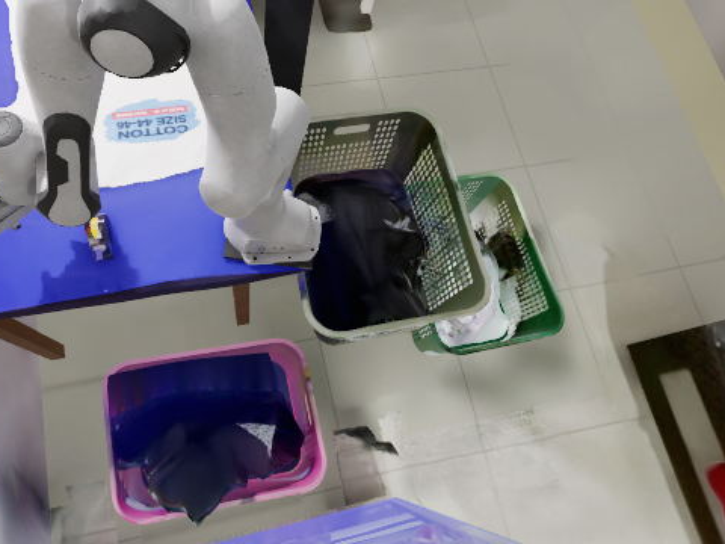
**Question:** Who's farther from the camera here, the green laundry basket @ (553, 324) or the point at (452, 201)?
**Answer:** the green laundry basket @ (553, 324)

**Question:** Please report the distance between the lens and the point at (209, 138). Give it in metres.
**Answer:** 0.80 meters

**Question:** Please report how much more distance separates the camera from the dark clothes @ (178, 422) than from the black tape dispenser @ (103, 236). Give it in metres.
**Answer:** 0.23 meters

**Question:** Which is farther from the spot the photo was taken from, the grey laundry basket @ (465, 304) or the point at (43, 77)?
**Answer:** the grey laundry basket @ (465, 304)

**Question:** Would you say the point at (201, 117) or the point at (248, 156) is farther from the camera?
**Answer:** the point at (201, 117)

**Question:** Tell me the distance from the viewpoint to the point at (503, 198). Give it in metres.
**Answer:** 1.97 meters

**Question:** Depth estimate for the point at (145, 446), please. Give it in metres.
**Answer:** 1.35 meters

